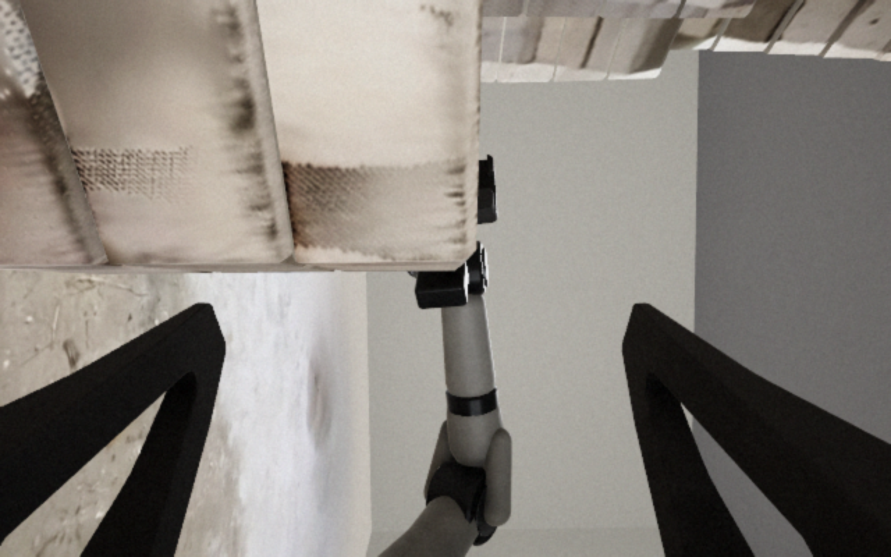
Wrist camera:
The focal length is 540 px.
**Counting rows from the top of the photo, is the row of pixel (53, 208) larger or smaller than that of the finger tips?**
The row number is smaller for pixel (53, 208).

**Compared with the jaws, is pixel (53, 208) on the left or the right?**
Aligning the TCP with pixel (53, 208) requires a shift to the left.

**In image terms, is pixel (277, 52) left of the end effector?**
Yes

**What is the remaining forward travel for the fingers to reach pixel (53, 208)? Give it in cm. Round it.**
The along-axis distance from the fingertips to pixel (53, 208) works out to 9 centimeters.

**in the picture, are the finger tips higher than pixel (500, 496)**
Yes.

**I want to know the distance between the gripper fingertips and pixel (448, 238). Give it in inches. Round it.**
The Euclidean distance from the gripper fingertips to pixel (448, 238) is 4 inches.

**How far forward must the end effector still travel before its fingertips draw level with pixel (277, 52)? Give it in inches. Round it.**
The approach-axis offset between the TCP and pixel (277, 52) is 4 inches.

